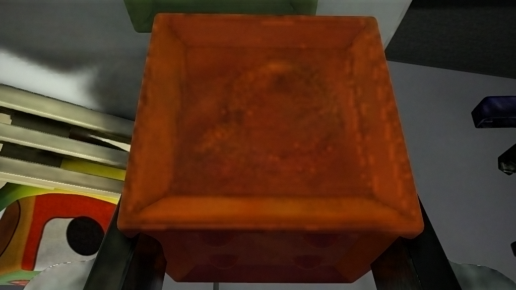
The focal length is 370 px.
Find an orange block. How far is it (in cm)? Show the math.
Pixel: (273, 197)
Edges: (130, 147), (407, 150)
Apparent span = √((407 - 130)² + (150 - 147)²) = 277 px
Physical span ≈ 5.4 cm
Depth = focal length × physical span / apparent span = 370 × 5.4 / 277 = 7.2 cm
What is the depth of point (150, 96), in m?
0.077
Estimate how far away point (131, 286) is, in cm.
6.3
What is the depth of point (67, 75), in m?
0.209
